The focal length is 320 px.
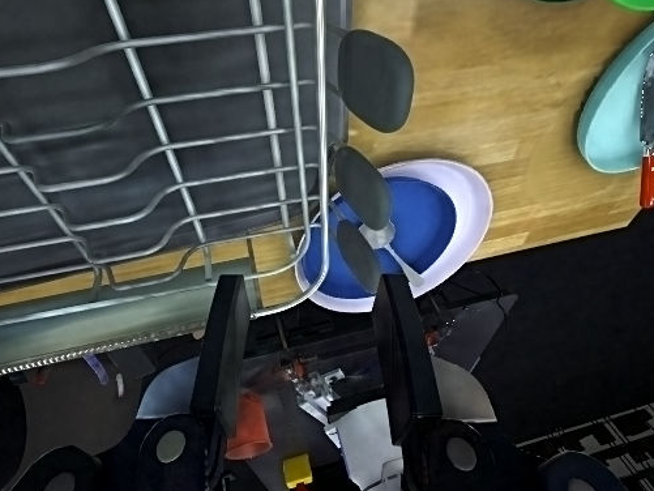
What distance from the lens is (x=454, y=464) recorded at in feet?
0.203

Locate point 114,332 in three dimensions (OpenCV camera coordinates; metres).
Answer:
(-0.159, 0.064, 0.232)

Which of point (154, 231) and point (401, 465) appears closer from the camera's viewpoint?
point (154, 231)

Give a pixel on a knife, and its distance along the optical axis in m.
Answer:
(650, 167), 0.394 m

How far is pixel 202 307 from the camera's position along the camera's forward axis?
0.810 ft

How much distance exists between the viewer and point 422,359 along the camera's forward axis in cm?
7.7

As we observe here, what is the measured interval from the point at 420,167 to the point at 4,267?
0.382 metres

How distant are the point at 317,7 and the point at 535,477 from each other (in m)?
0.145

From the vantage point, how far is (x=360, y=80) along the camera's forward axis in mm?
145

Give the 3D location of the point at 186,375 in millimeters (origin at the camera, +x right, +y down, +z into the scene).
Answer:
(-33, 30, 74)

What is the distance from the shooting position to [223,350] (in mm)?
75

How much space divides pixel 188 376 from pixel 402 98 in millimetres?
120

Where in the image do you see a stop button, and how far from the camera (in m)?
(293, 474), 0.929 m

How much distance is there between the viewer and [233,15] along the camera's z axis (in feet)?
0.598

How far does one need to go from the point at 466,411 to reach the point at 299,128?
0.154m

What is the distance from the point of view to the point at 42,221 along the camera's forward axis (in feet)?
0.746

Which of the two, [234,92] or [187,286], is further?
[187,286]

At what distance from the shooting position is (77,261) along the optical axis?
259 millimetres

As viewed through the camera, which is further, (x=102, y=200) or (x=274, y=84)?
(x=102, y=200)
